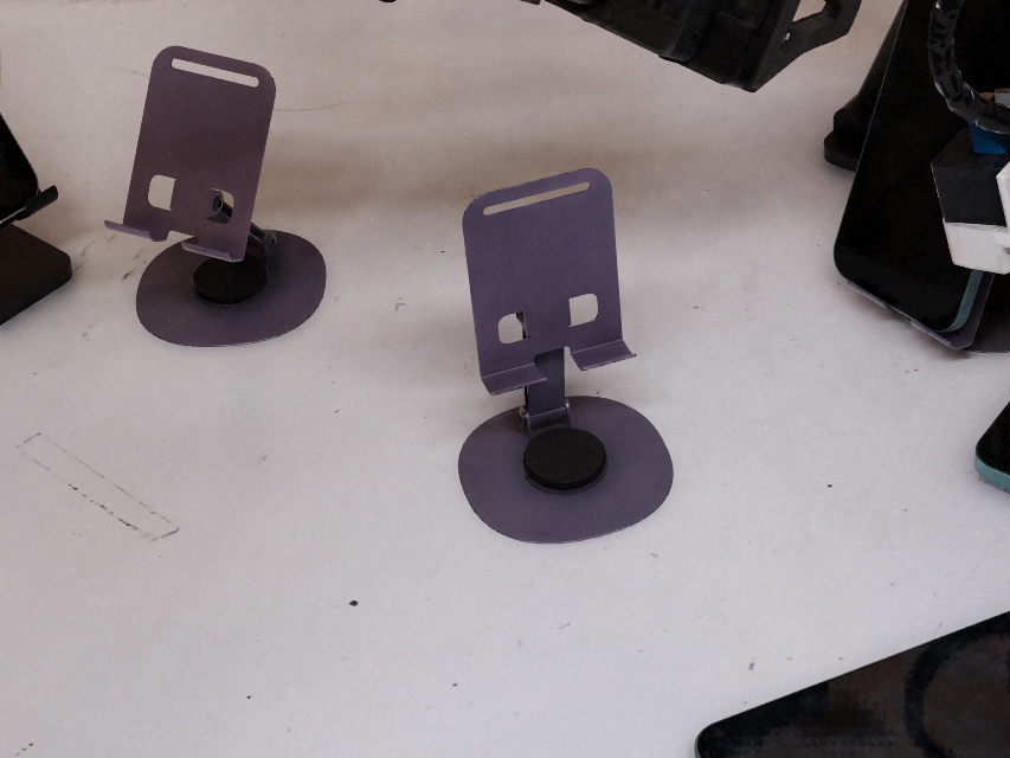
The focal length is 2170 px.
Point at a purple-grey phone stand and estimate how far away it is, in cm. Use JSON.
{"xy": [513, 254], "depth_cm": 80.1}
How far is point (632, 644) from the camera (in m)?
0.789
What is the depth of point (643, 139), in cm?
103.7
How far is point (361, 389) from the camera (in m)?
0.903
